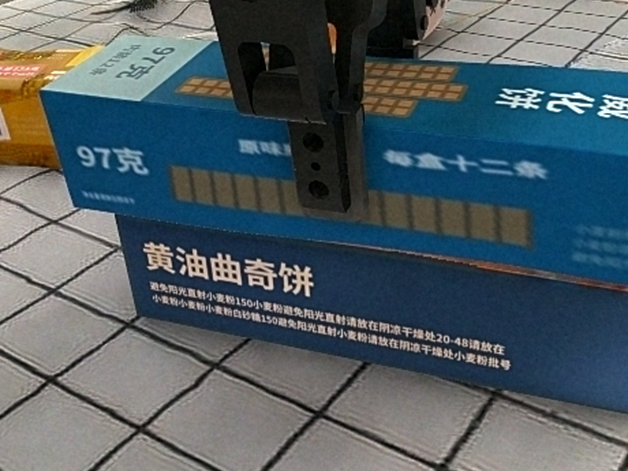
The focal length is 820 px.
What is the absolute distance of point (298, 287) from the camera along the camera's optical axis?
0.30 metres

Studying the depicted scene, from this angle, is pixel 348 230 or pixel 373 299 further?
pixel 373 299

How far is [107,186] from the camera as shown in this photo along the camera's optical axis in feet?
0.94

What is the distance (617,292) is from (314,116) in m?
0.11

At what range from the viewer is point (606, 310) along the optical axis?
252 millimetres

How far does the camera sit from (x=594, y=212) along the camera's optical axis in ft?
0.73

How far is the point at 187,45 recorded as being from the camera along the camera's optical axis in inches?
11.65

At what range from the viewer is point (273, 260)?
0.29 metres

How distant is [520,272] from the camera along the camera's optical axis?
10.16 inches

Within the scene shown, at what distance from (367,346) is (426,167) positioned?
3.40 inches

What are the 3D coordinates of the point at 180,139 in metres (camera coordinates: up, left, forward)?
(0.030, 0.042, 0.263)

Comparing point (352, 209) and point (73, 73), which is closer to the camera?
point (352, 209)

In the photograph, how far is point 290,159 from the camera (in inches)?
9.91

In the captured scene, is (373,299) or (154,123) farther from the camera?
(373,299)

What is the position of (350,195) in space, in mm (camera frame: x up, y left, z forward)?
(12, -11, 247)

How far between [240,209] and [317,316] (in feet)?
0.18

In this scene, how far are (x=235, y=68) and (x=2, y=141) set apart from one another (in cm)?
29.7
